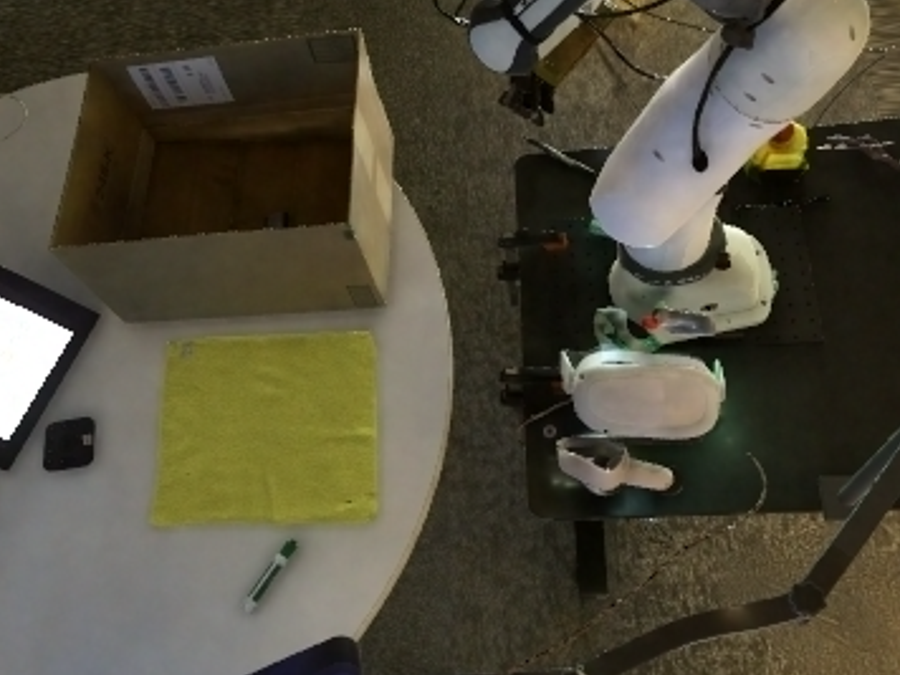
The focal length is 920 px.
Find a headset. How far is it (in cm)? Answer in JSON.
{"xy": [678, 405], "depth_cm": 106.6}
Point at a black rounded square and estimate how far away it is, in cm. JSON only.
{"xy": [66, 448], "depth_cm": 150.1}
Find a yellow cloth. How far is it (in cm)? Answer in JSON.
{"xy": [271, 428], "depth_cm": 146.9}
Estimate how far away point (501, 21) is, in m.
1.017
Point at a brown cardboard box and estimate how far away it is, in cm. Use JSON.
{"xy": [238, 132], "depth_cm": 171.2}
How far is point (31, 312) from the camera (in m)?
1.571
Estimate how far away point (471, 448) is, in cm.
215.8
